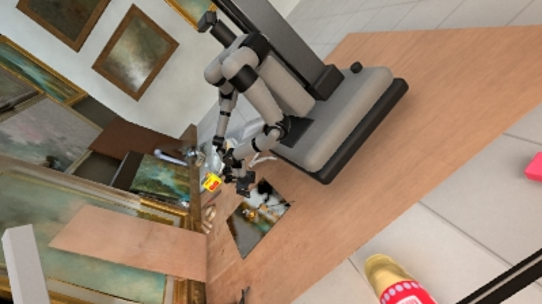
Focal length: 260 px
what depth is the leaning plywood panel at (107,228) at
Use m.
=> 1.22 m or so.
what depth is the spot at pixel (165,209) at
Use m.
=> 1.61 m or so.
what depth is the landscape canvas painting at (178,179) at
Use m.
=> 2.05 m or so.
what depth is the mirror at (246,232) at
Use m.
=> 1.30 m or so.
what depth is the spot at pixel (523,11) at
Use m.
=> 1.06 m or so.
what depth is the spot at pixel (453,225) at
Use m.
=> 0.78 m or so.
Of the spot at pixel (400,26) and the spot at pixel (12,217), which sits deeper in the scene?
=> The spot at pixel (400,26) is farther.
